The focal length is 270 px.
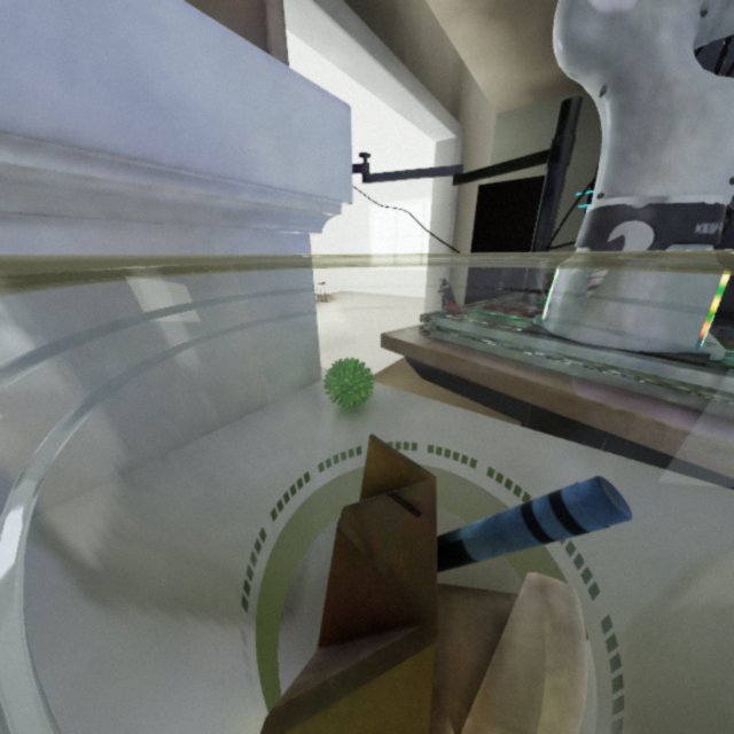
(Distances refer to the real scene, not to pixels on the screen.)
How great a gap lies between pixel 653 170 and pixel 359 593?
0.412 metres

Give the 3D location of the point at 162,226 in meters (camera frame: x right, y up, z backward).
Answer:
(-0.107, 0.073, -0.142)

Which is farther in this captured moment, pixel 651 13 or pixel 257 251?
pixel 651 13

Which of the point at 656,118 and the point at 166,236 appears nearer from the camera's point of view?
the point at 166,236

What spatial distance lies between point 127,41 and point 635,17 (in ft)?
1.310

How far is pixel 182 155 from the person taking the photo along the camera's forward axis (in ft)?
0.406

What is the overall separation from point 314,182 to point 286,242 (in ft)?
0.145

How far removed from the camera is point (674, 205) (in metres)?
0.255

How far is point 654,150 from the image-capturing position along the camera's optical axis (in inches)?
10.02

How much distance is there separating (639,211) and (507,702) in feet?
1.302

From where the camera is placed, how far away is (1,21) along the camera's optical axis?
82mm

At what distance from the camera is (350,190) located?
21.2 centimetres

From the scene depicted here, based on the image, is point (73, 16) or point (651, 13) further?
point (651, 13)

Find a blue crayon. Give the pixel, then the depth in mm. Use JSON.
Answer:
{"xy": [531, 518], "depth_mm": 55}

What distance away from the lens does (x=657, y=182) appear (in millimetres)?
258

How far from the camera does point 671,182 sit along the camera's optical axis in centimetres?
25.3

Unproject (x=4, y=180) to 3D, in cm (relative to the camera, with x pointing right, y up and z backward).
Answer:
(-12.8, 6.6, -9.6)

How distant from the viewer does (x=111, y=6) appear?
98mm
